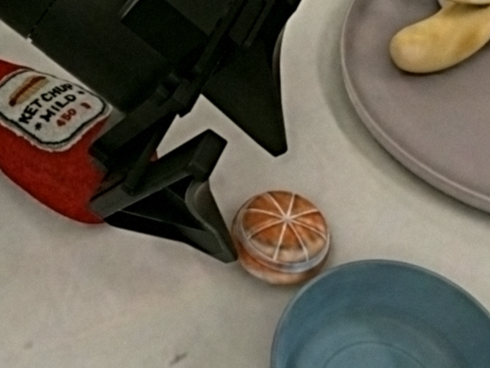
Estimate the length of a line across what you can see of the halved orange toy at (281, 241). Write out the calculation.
Actual size ≈ 5.5 cm
Edges: (267, 191), (294, 284)
Apparent size = √((294 − 267)² + (284 − 191)²) = 97 px
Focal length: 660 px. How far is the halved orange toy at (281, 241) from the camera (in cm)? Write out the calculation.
Depth = focal length × actual size / apparent size = 660 × 5.5 / 97 = 37.4 cm
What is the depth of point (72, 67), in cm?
30.5
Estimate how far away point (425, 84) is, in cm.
47.1
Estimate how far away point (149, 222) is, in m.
0.349
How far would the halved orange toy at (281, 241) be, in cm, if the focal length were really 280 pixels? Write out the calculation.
Depth = focal length × actual size / apparent size = 280 × 5.5 / 97 = 15.9 cm
